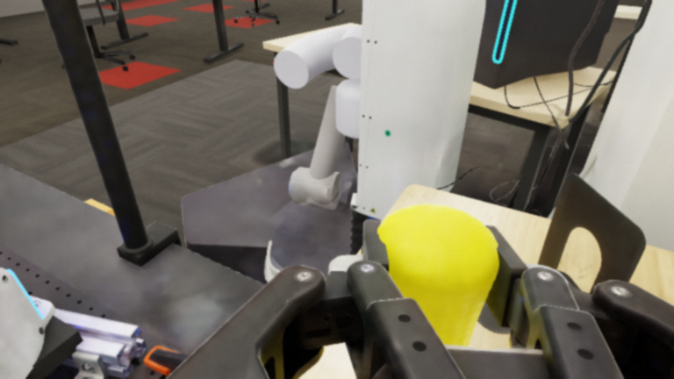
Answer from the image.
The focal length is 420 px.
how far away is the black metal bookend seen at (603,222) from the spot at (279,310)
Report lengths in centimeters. 40.7 centimeters
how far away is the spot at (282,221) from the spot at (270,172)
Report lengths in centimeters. 37.0 centimeters
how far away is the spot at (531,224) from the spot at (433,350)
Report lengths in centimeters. 60.0 centimeters
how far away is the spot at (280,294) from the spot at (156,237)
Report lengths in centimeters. 65.9 centimeters
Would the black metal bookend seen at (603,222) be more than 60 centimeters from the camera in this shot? no
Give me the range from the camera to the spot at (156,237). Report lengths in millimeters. 699 millimeters
